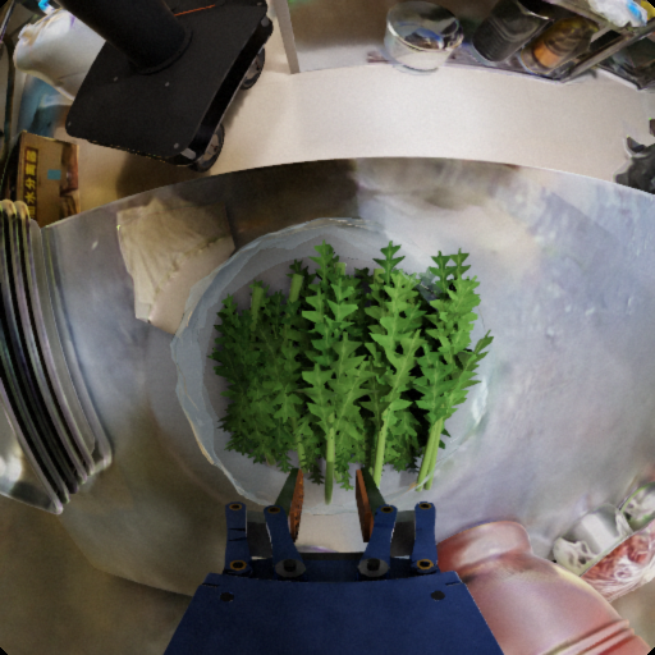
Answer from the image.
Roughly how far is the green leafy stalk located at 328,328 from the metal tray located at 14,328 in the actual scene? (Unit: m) 0.277 meters
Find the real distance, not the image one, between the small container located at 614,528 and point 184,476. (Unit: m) 0.621 meters
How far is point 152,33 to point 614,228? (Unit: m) 0.900 meters
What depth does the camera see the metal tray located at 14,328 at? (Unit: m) 0.180 meters
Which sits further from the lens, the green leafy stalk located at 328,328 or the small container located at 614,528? the small container
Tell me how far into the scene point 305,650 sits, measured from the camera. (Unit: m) 0.047 meters
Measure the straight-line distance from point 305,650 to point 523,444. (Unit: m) 0.330 meters
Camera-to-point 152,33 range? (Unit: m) 0.403 meters
